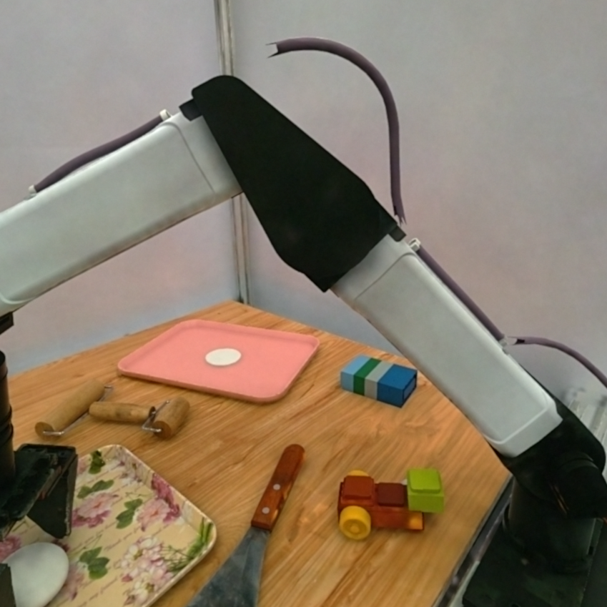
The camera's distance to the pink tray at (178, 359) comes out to 760mm.
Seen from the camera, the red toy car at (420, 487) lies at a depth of 406mm.
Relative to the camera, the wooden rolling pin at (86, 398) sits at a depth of 616mm.
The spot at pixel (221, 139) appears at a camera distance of 214mm.
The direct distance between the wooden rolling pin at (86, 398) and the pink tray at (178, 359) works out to 173mm.
